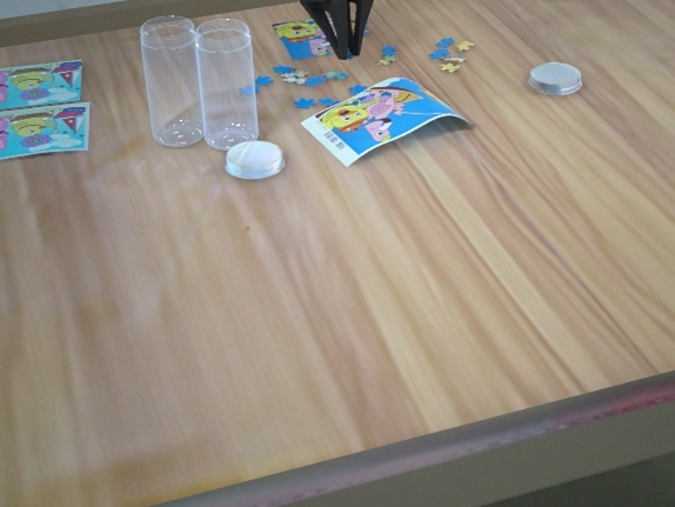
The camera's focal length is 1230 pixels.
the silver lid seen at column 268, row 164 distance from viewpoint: 118 cm
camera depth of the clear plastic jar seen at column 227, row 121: 120 cm
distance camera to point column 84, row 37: 146 cm
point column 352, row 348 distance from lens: 97 cm
